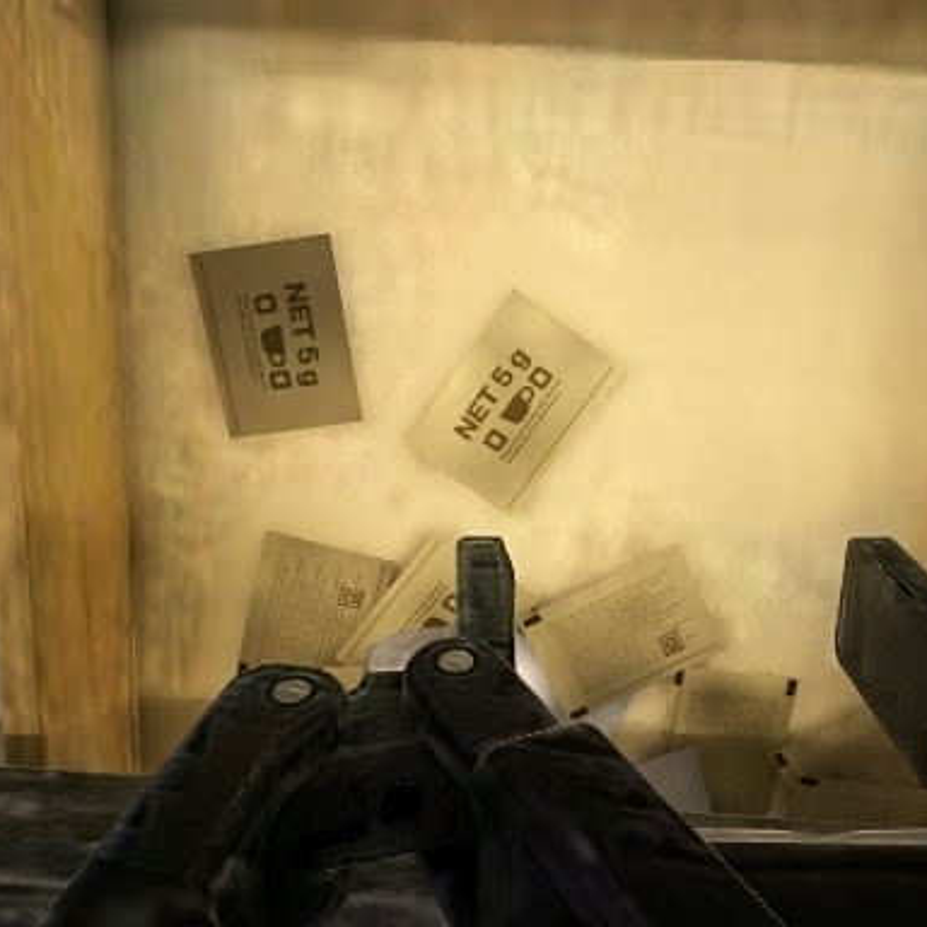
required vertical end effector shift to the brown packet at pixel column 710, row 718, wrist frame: down: 136 mm
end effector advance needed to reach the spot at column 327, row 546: 171 mm
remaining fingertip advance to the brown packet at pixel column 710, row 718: 167 mm
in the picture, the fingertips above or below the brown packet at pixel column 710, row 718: above
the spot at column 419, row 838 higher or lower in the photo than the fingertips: lower
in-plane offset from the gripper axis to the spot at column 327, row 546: left: 81 mm / down: 70 mm
